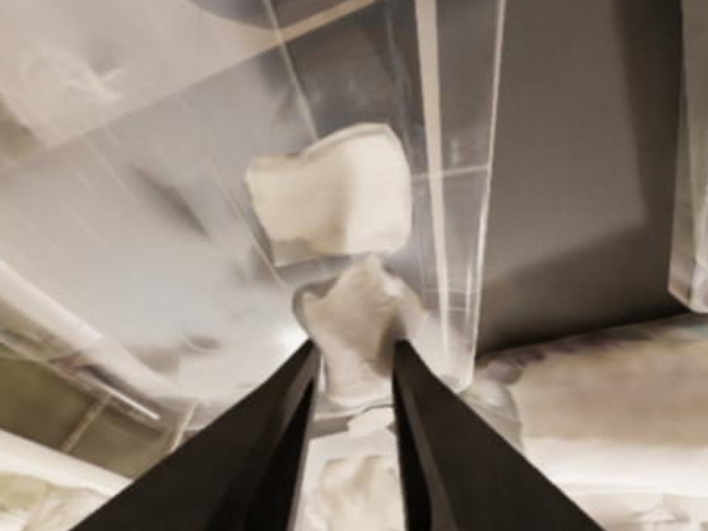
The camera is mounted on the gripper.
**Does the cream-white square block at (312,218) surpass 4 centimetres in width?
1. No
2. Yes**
2.

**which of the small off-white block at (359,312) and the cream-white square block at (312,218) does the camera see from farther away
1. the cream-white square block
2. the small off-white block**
1.

